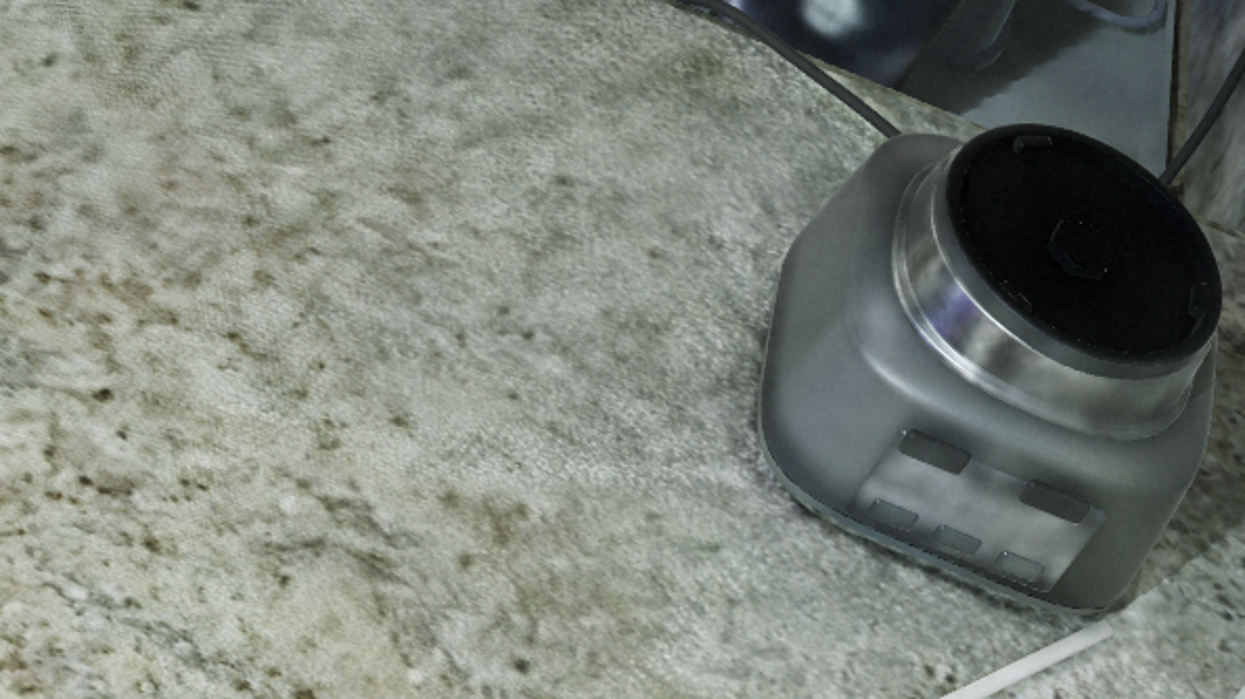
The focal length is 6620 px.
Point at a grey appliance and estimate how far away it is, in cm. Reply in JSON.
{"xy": [1059, 277], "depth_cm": 256.5}
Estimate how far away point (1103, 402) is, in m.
2.553
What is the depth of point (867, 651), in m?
2.559
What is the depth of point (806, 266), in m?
2.621
